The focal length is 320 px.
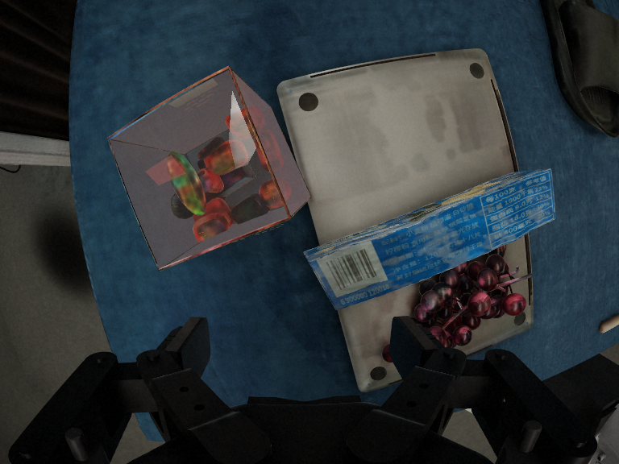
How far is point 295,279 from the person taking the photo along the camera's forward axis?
0.915 feet

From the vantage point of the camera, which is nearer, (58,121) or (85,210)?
(85,210)

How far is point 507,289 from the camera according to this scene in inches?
10.02

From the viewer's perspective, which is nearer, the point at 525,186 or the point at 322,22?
the point at 525,186

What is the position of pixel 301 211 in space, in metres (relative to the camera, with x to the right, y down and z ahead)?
(-0.007, -0.017, 0.271)

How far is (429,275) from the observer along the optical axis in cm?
21.6

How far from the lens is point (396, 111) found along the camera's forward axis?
250 mm

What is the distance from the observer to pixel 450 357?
0.095 m

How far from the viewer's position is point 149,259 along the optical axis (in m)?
0.272

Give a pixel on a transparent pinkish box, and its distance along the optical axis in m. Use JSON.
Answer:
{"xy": [212, 151], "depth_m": 0.150}

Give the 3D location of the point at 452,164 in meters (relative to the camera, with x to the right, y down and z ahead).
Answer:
(0.125, -0.059, 0.257)

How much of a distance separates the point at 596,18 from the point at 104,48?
1.710 ft

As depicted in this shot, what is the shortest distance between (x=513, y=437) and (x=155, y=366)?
0.350 feet

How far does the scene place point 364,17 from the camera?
0.817 ft

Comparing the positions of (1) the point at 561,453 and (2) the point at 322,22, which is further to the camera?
(2) the point at 322,22

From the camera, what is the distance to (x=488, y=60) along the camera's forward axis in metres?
0.248

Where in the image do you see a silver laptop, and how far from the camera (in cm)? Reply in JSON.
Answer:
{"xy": [392, 152], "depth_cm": 25.5}

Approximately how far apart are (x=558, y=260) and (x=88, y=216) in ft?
1.653

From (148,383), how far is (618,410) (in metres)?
0.707
